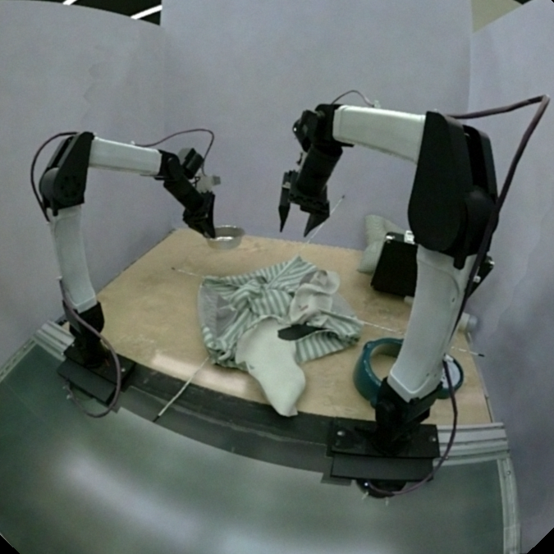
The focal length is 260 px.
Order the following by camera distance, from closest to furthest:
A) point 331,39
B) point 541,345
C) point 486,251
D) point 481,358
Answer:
point 486,251, point 541,345, point 481,358, point 331,39

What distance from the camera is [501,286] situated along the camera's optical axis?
19.77 inches

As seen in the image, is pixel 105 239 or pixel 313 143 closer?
pixel 313 143

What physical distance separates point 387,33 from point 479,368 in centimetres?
107.7

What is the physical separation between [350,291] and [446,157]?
62.3cm

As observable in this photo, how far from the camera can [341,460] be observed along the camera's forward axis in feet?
1.143

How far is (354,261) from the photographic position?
0.926 m

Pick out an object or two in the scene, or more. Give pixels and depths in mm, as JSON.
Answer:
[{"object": "silver metal bowl", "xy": [223, 238], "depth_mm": 752}, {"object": "green striped cloth", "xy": [265, 309], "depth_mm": 628}]

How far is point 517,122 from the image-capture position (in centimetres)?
38.2

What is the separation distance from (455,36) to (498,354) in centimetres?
102.4

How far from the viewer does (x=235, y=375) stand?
20.42 inches

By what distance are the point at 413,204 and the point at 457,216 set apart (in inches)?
2.05

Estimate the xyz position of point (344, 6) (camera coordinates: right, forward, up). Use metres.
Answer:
(0.237, 0.538, 0.916)

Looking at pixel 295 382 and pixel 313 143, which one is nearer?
pixel 313 143

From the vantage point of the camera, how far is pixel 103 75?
1.761ft

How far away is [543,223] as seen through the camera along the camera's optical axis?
342 millimetres

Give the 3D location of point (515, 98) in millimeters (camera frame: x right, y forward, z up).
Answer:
(612, 359, 442)

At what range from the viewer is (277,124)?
0.844m
